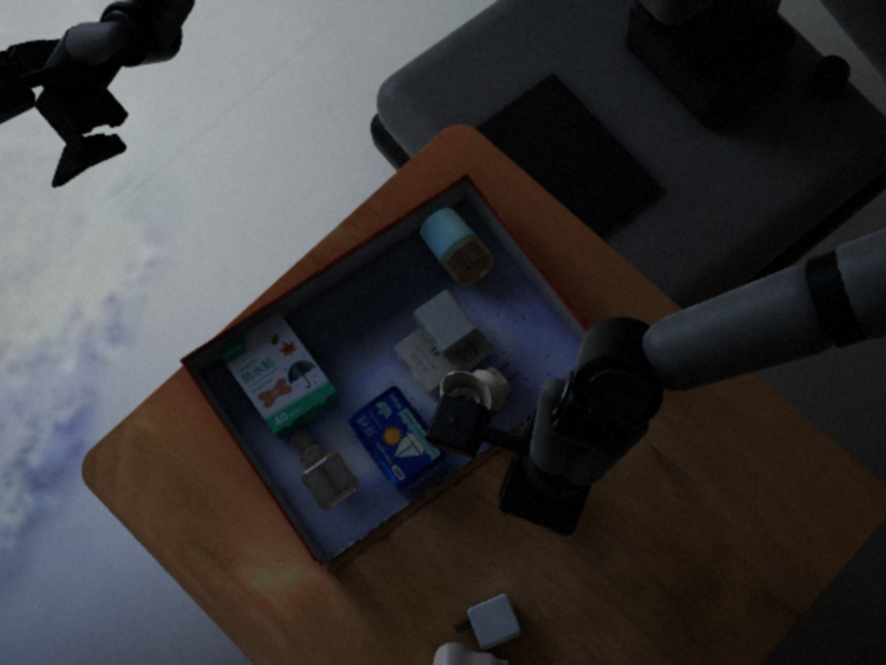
the clear bottle at <322, 467> width (real) (cm) = 4.1
the clear bottle at <322, 467> longest dimension (cm) = 5.7
